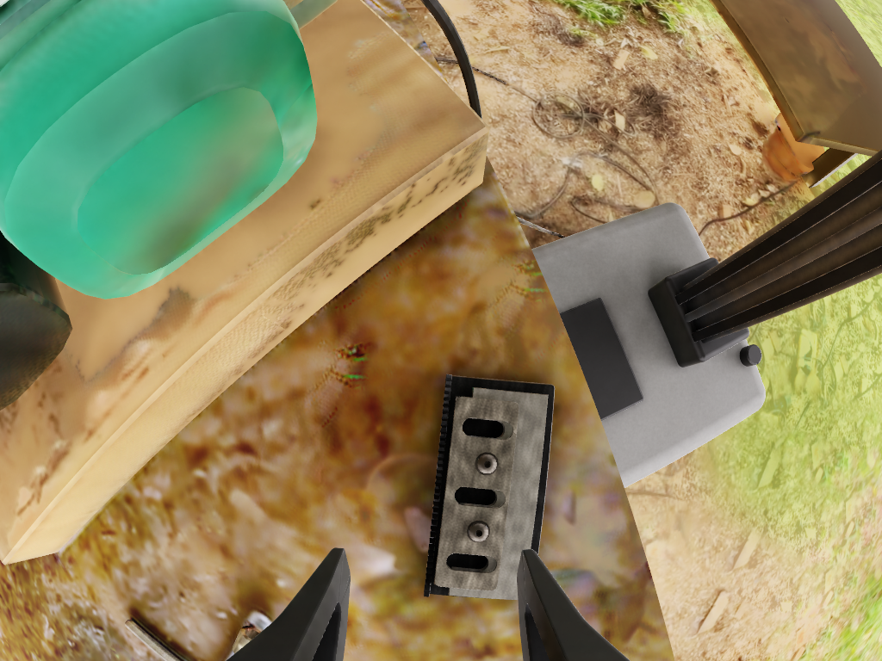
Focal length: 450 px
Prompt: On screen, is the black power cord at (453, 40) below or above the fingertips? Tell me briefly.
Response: The black power cord at (453, 40) appears above the fingertips in the photo.

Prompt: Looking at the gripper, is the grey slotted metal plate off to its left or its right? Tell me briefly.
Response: I'm going with right.

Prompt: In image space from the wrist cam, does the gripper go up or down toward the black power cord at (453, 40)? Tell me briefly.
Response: Up, in its own frame.

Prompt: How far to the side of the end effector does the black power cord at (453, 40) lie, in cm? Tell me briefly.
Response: 0.8 cm right to line up with the black power cord at (453, 40).

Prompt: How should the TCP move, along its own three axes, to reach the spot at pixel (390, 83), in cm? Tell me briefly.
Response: To get to the spot at pixel (390, 83): 1.8 cm left, 12.7 cm up and 10.9 cm forward.

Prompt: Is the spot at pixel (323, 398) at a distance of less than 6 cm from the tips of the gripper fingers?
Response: No

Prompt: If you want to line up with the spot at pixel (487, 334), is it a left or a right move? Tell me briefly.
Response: From what I can see, right.

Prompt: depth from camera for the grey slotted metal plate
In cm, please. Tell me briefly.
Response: Roughly 16.3 cm.

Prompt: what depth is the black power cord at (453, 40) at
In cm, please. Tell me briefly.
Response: Depth: 19.3 cm.

